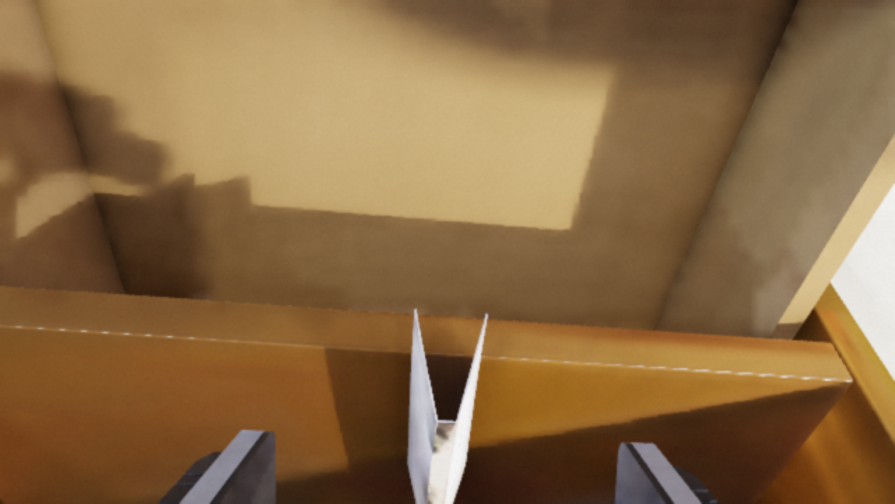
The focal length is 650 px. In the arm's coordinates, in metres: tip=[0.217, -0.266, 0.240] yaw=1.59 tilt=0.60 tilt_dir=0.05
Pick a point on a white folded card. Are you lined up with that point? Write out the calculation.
White folded card: at (432, 448)
Spot straight below the gripper: (447, 93)
Offset right in the picture ≈ -0.004 m
Offset up in the picture ≈ -0.035 m
Picture right, in the arm's axes = (cos(yaw), sin(yaw)) = (cos(1.59), sin(1.59)) = (-0.019, 1.000)
Picture up, in the arm's axes = (-sin(yaw), cos(yaw)) = (-1.000, -0.019)
Move = offset right · picture right + offset up · picture up = -0.004 · (-0.019, 1.000) + (-0.035) · (-1.000, -0.019) = (0.035, -0.003) m
New position = tip + move = (0.217, -0.266) + (0.035, -0.003) = (0.252, -0.269) m
Distance to move = √(0.035² + (-0.003)²) = 0.035 m
Lined up (within 0.02 m)? 0.035 ≥ 0.02, so no
